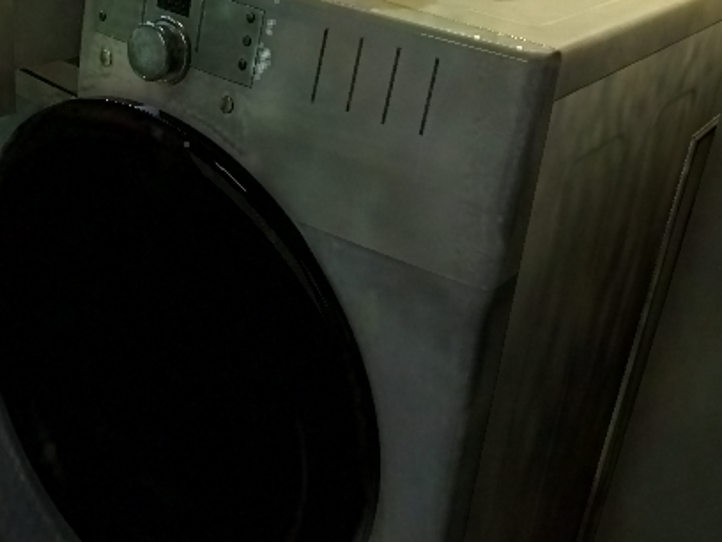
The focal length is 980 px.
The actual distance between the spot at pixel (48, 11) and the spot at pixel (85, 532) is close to five hundred ninety-seven millimetres.
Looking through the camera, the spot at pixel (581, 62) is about seven hundred thirty-three millimetres away.
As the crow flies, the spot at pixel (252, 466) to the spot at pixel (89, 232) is two hundred eighty-four millimetres.
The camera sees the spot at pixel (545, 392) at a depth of nine hundred seventy-nine millimetres.
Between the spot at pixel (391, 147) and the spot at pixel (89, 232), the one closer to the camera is the spot at pixel (391, 147).
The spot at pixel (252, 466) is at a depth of nine hundred sixty millimetres.
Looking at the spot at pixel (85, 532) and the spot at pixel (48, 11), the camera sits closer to the spot at pixel (48, 11).
